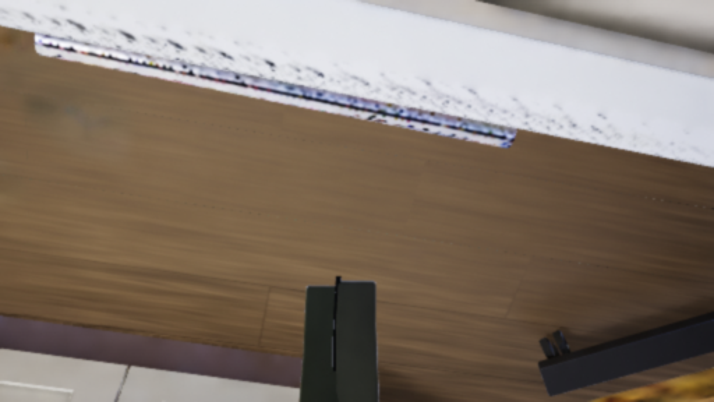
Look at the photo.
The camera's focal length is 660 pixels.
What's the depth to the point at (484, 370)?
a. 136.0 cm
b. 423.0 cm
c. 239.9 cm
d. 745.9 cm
a
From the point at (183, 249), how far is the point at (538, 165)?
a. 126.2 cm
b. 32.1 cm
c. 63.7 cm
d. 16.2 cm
c
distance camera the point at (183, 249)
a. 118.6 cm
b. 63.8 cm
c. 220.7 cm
a
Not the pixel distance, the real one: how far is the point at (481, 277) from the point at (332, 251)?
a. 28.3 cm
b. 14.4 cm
a
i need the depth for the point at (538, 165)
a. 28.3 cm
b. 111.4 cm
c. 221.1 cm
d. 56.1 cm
b
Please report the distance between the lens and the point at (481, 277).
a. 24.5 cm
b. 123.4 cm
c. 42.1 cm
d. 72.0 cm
b
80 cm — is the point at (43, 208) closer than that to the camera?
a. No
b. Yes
a
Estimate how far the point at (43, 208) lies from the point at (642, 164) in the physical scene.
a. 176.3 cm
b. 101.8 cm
b
